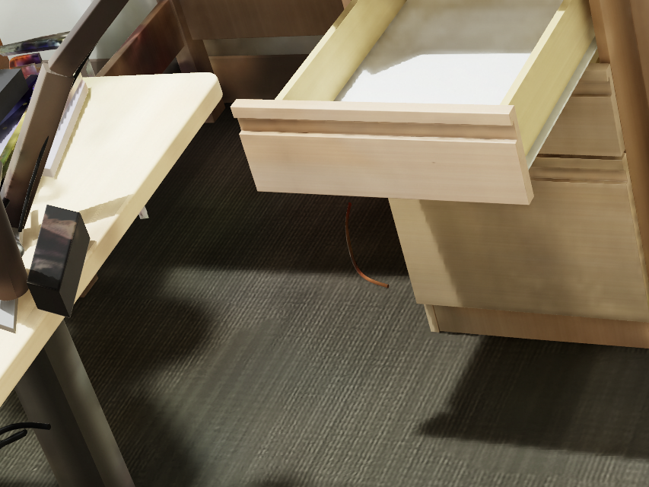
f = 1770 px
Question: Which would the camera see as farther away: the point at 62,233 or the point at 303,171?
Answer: point at 303,171

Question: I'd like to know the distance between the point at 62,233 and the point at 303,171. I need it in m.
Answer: 0.60

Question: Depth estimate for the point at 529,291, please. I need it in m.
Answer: 2.70

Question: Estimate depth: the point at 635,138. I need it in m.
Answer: 2.52

